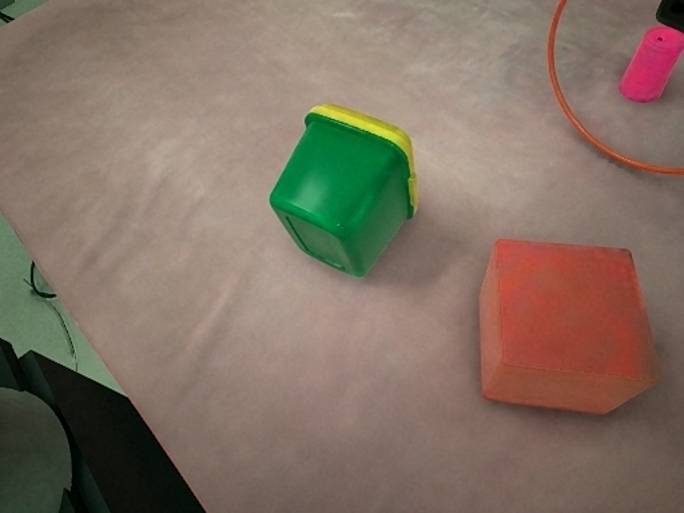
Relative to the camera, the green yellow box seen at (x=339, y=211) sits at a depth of 26.3cm.
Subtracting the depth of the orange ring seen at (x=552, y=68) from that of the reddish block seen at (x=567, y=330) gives -11.6cm.
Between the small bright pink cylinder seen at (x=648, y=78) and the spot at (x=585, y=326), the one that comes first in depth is the spot at (x=585, y=326).
